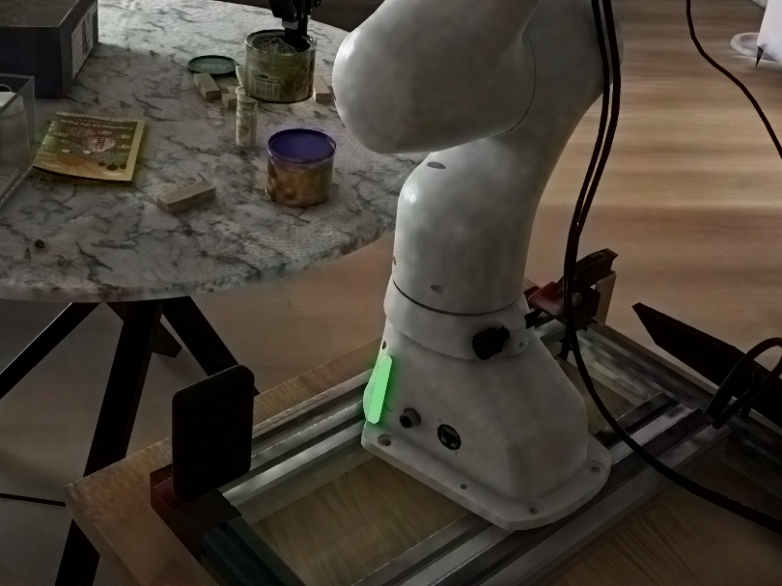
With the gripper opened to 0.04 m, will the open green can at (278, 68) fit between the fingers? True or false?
false
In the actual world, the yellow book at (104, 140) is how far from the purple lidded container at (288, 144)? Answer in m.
0.28 m
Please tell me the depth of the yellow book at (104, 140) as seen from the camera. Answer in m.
1.43 m
